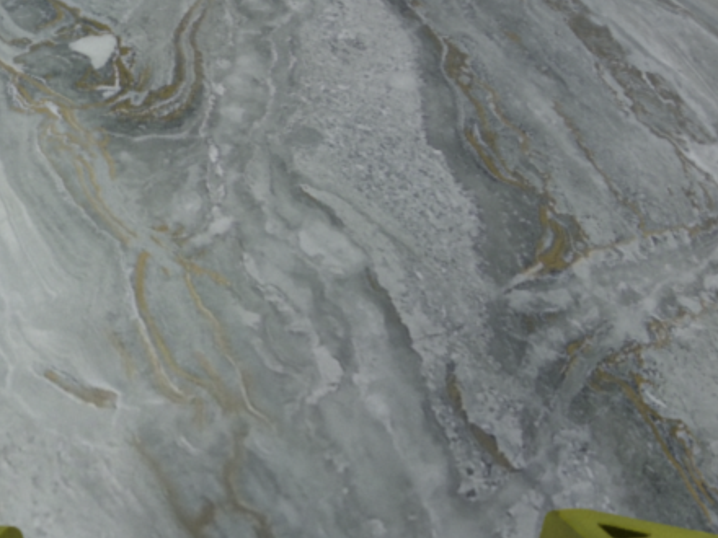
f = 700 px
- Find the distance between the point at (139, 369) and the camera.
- Approximately 195 mm.
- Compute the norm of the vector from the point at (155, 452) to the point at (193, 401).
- Approximately 19 mm.
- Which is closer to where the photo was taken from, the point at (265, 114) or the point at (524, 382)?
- The point at (524, 382).
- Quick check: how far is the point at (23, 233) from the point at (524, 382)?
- Approximately 171 mm.
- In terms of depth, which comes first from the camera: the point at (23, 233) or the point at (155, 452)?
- The point at (155, 452).
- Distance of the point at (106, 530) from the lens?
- Approximately 169 mm.
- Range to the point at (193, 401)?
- Approximately 193 mm.
